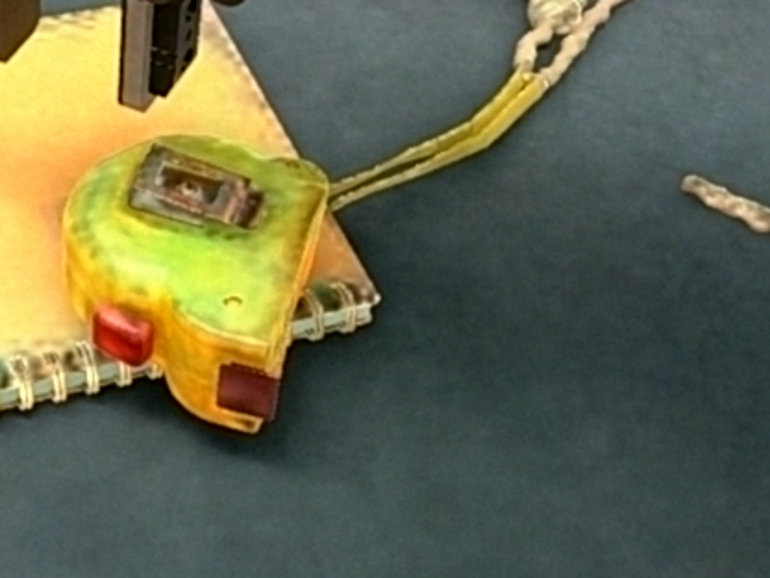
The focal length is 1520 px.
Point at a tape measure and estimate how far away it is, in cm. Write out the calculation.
Position in the image: (204, 291)
Endpoints: (63, 241), (297, 300)
Size in pixels = √((297 − 63)² + (300 − 241)²) = 241 px
Physical size ≈ 6.3 cm
Distance = focal length × physical size / size in pixels = 1520 × 6.3 / 241 = 39.7 cm
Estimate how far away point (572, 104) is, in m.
0.51
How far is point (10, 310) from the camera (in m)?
0.41
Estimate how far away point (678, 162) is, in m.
0.49
